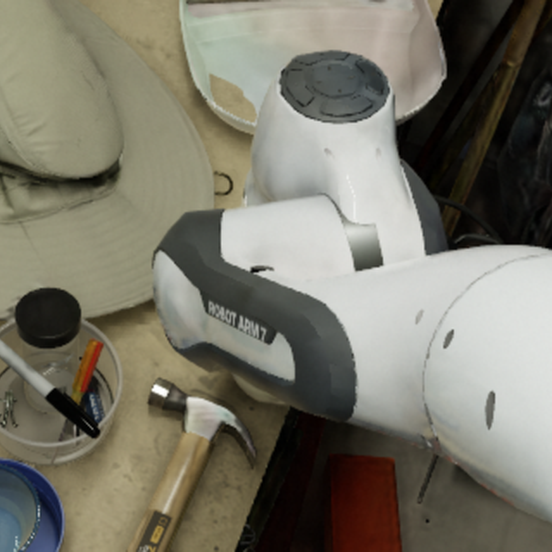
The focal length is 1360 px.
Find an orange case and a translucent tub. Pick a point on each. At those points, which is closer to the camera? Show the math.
Orange case: pixel (375, 516), depth ≈ 196.8 cm
Translucent tub: pixel (57, 454), depth ≈ 105.5 cm
Comparison: 105.5 < 196.8
Answer: translucent tub
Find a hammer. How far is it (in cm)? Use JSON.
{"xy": [183, 468], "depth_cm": 106.8}
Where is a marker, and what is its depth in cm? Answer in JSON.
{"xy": [38, 380], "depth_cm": 103.7}
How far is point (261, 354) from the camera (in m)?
0.713
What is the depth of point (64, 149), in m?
1.103
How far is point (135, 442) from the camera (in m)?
1.099
